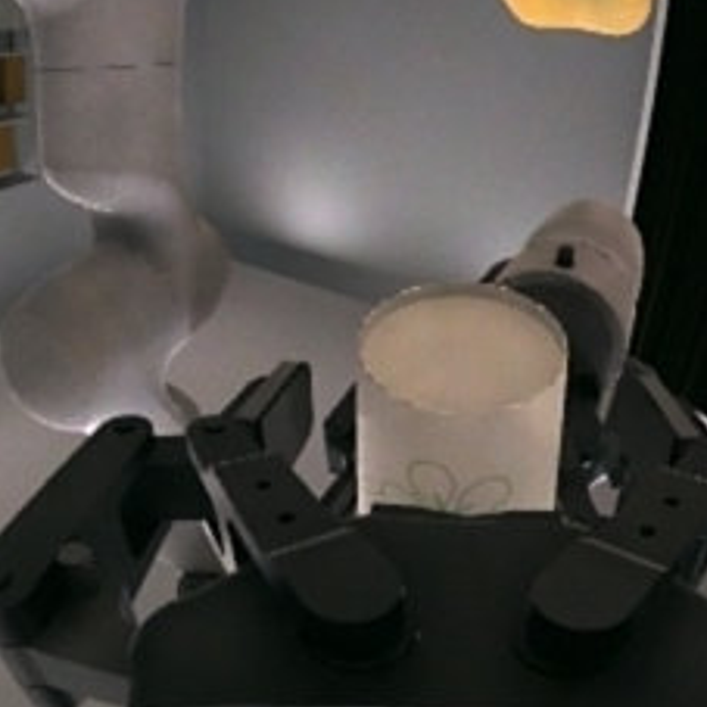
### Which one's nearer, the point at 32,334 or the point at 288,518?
The point at 288,518.

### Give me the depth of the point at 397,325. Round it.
15 cm.

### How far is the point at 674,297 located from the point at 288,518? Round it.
150 cm.

